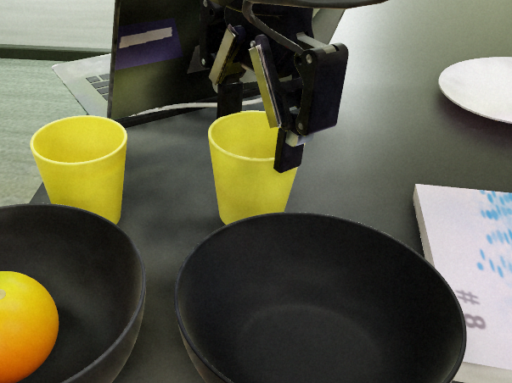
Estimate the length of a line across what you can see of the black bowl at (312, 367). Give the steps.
Actual size ≈ 17.2 cm
Opposite edges: (178, 272), (451, 381)
Size in the image = √((451 − 178)² + (381 − 272)²) = 294 px
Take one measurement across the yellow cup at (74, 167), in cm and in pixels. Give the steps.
Actual size ≈ 7.0 cm
Opposite edges: (36, 164), (123, 171)
Size in the image = √((123 − 36)² + (171 − 164)²) = 87 px
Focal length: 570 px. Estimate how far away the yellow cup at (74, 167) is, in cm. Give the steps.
Distance from the camera = focal length × actual size ÷ size in the image = 570 × 7.0 ÷ 87 = 45.9 cm
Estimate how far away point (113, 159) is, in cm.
45.0
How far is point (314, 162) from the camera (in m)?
0.589
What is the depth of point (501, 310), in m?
0.396
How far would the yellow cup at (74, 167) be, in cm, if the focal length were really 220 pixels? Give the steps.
Distance from the camera = focal length × actual size ÷ size in the image = 220 × 7.0 ÷ 87 = 17.7 cm
